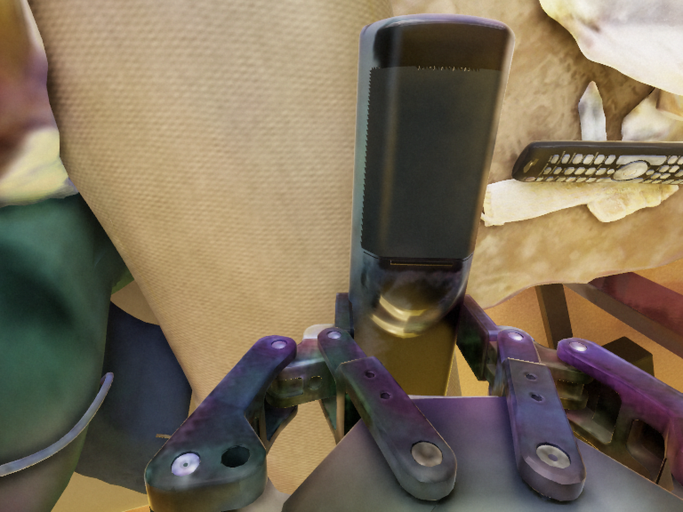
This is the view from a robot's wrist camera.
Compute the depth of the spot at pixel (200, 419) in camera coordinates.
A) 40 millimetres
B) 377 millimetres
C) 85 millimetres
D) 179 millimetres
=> C) 85 millimetres
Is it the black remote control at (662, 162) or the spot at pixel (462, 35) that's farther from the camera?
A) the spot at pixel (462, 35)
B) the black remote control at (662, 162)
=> B) the black remote control at (662, 162)
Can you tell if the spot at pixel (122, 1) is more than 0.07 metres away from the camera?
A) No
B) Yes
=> B) Yes
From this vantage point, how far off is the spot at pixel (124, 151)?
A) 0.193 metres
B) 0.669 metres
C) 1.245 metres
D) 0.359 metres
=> A) 0.193 metres
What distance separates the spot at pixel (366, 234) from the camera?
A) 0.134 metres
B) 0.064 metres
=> A) 0.134 metres
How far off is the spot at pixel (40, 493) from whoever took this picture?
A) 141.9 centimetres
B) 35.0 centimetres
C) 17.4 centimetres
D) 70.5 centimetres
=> C) 17.4 centimetres
